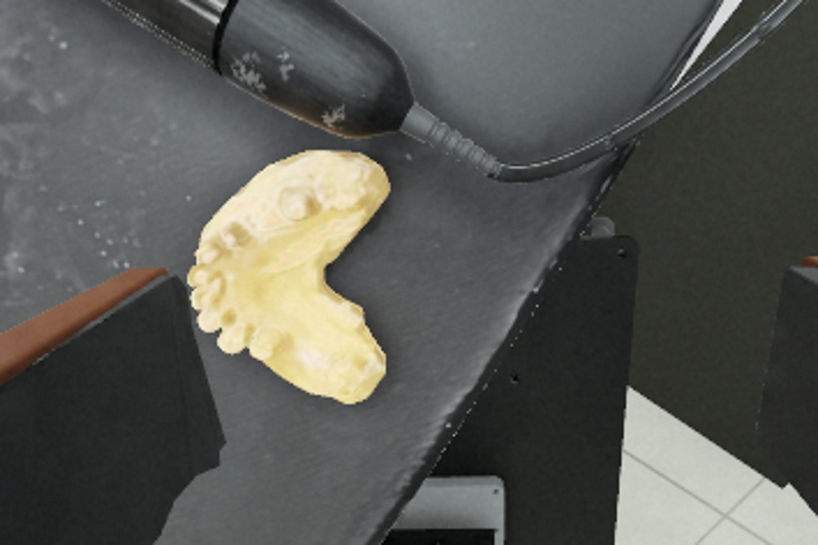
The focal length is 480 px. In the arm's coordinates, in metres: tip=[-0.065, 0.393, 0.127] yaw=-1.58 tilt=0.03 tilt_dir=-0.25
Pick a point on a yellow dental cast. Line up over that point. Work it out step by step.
Yellow dental cast: at (253, 236)
Going straight down, the gripper lands at: (469, 211)
Error right in the picture ≈ -0.058 m
Error up in the picture ≈ -0.003 m
Picture right, in the arm's axes = (cos(yaw), sin(yaw)) = (cos(-1.58), sin(-1.58)) = (-0.009, -1.000)
Picture up, in the arm's axes = (-sin(yaw), cos(yaw)) = (1.000, -0.009)
Move = error right * picture right + error up * picture up = -0.058 * (-0.009, -1.000) + (-0.003) * (1.000, -0.009) = (-0.002, 0.058) m
Goal = tip + move = (-0.065, 0.393) + (-0.002, 0.058) = (-0.067, 0.451) m
Length of the move = sqrt((-0.002)^2 + 0.058^2) = 0.058 m
Lined up before the move (within 0.02 m)? 0.058 >= 0.02, so no
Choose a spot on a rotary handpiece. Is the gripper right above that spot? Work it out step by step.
Rotary handpiece: at (366, 98)
Going straight down, the gripper lands at: (469, 211)
Error right in the picture ≈ -0.023 m
Error up in the picture ≈ 0.033 m
Picture right, in the arm's axes = (cos(yaw), sin(yaw)) = (cos(-1.58), sin(-1.58)) = (-0.009, -1.000)
Picture up, in the arm's axes = (-sin(yaw), cos(yaw)) = (1.000, -0.009)
Move = error right * picture right + error up * picture up = -0.023 * (-0.009, -1.000) + 0.033 * (1.000, -0.009) = (0.033, 0.023) m
Goal = tip + move = (-0.065, 0.393) + (0.033, 0.023) = (-0.032, 0.416) m
Length of the move = sqrt(0.033^2 + 0.023^2) = 0.040 m
Lined up (within 0.02 m)? 0.040 >= 0.02, so no
